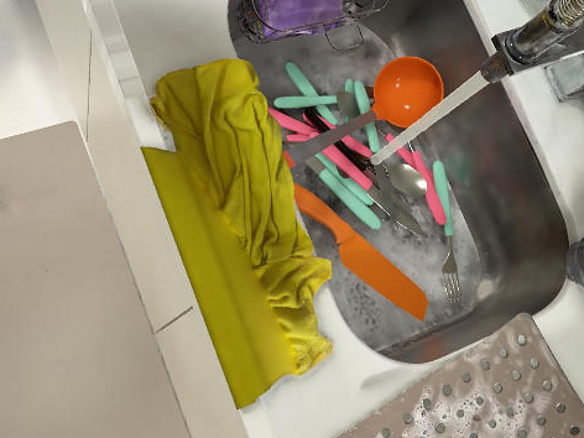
Q1. Taking depth into account, what's the distance between the yellow cloth @ <220, 202> and the large orange knife @ <396, 285>, in cm? Round it. Number only.
A1. 35

Q2. please estimate depth for the orange ladle @ <396, 81>
Use cm. Round it. Number only.
A2. 101

Q3. The mint green handled knife @ <343, 193> is how far from the camera, in cm? Round it. Number only.
A3. 97

Q4. Please identify which of the large orange knife @ <396, 285> and the yellow cloth @ <220, 202> is nearest the camera.
A4. yellow cloth

Q5. From the camera's point of view, is the brown perforated mat @ <437, 410> or the metal spoon @ <401, 175> farther away?
A5. metal spoon

